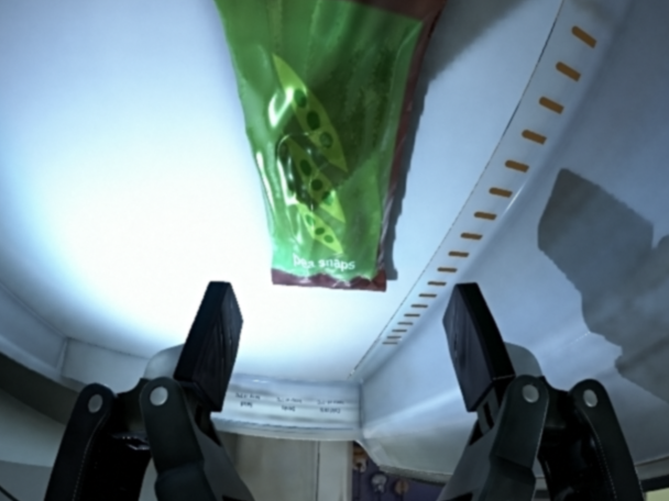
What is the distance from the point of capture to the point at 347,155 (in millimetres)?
85

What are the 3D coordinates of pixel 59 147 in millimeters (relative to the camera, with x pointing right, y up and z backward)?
(-129, 49, -89)

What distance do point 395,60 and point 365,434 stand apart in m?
0.44

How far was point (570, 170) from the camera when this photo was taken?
0.08 metres

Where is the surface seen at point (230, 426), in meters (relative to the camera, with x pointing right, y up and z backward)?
(-0.159, -0.267, -0.373)

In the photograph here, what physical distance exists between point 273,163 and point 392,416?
0.871ft

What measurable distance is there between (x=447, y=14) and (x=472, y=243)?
0.11 m

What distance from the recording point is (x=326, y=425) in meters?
0.37

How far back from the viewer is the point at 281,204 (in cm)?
10.8

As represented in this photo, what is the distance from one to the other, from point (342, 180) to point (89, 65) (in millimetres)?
105

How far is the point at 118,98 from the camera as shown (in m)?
0.08

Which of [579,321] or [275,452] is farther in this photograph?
[275,452]

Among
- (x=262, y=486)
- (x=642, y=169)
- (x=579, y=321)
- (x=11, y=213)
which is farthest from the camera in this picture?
(x=262, y=486)

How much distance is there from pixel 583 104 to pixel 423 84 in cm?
6.3

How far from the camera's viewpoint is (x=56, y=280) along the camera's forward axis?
7.49 inches

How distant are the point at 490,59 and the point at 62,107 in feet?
0.53

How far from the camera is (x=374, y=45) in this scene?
2.41 inches

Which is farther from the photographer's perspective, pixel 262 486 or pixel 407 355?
pixel 262 486

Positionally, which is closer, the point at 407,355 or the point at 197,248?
the point at 197,248

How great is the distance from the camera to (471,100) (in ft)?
0.27

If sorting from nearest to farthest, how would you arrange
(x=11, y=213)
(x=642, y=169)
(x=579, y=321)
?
1. (x=642, y=169)
2. (x=579, y=321)
3. (x=11, y=213)

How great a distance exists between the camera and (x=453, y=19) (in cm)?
6.2

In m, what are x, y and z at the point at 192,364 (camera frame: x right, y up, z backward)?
(-0.036, -0.029, -0.065)
